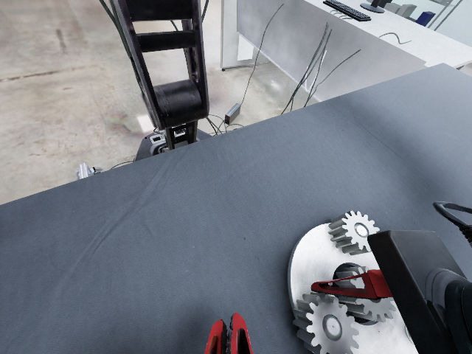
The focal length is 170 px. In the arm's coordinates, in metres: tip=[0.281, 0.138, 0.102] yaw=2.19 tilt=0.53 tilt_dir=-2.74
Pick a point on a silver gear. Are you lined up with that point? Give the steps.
Silver gear: at (316, 341)
Where the gripper would land: (222, 305)
Error right in the picture ≈ 0.068 m
Error up in the picture ≈ -0.019 m
Picture right, in the arm's axes = (cos(yaw), sin(yaw)) = (cos(2.19), sin(2.19)) = (-0.580, 0.814)
Picture up, in the arm's axes = (-sin(yaw), cos(yaw)) = (-0.814, -0.580)
Move = error right · picture right + error up · picture up = 0.068 · (-0.580, 0.814) + (-0.019) · (-0.814, -0.580) = (-0.024, 0.066) m
New position = tip + move = (0.281, 0.138) + (-0.024, 0.066) = (0.257, 0.204) m
Distance to move = √((-0.024)² + 0.066²) = 0.070 m
Lined up (within 0.02 m)? 0.070 ≥ 0.02, so no
